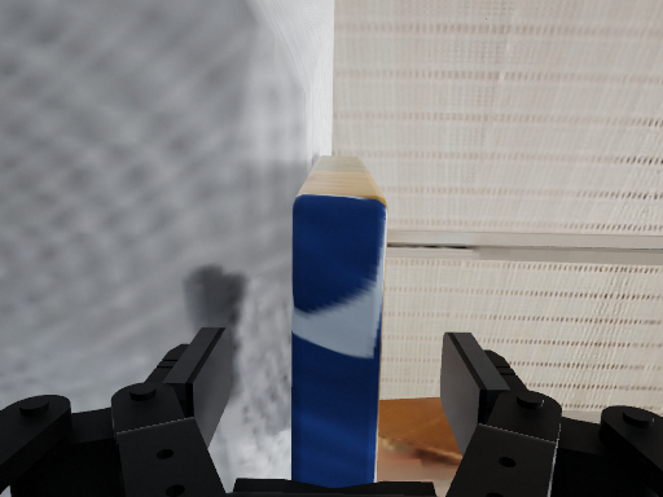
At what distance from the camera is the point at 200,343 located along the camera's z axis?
0.443 ft

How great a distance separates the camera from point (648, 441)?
0.093m

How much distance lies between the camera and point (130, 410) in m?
0.101

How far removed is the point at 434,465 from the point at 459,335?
1.677 ft

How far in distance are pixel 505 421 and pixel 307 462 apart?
0.057m

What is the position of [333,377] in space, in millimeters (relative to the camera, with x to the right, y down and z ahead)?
(0, 31, 130)

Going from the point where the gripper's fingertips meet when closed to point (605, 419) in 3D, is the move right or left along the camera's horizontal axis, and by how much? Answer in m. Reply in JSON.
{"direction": "right", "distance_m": 0.050}

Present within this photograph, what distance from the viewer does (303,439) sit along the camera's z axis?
0.439 feet

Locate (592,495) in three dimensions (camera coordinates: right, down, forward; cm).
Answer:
(4.8, 4.6, 9.9)

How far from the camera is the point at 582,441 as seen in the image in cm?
10.2

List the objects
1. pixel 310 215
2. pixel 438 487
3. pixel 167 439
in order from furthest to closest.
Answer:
1. pixel 438 487
2. pixel 310 215
3. pixel 167 439

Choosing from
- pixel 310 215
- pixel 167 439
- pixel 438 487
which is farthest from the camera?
pixel 438 487

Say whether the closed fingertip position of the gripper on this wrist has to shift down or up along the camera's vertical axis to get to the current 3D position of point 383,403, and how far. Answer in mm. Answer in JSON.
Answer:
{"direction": "down", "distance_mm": 173}

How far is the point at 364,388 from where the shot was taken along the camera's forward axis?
0.130 meters

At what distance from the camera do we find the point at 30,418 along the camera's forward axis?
0.097 m

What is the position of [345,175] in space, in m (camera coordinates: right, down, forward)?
(0.004, -0.023, 0.170)

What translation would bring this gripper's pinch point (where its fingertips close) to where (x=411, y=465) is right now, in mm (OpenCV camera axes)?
(88, 210, 449)

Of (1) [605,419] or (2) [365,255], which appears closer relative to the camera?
(1) [605,419]

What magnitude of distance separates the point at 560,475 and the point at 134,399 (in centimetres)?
8.2

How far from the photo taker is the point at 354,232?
122 millimetres

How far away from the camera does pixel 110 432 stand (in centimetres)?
10.2

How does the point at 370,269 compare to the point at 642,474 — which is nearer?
the point at 642,474

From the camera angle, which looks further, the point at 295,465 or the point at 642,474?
the point at 295,465

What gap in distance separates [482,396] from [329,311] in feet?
0.126

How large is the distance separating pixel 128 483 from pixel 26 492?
40mm

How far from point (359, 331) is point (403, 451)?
1.783 ft

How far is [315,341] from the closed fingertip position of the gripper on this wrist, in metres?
0.025
